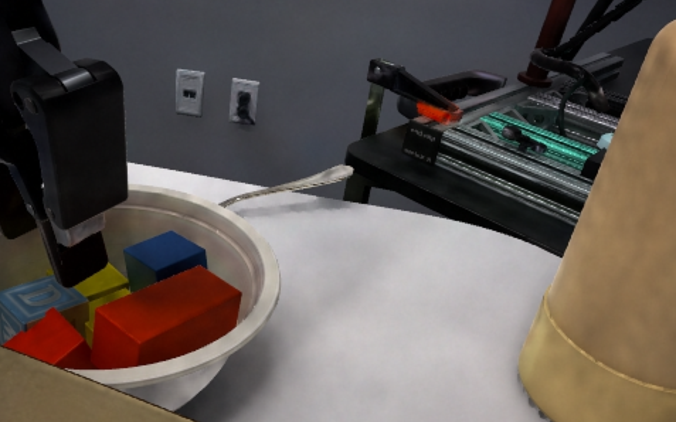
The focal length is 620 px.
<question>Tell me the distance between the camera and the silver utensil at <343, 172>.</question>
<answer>49.2 cm</answer>
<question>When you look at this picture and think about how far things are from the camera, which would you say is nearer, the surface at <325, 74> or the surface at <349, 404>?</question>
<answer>the surface at <349, 404></answer>
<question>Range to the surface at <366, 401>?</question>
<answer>31.9 cm</answer>
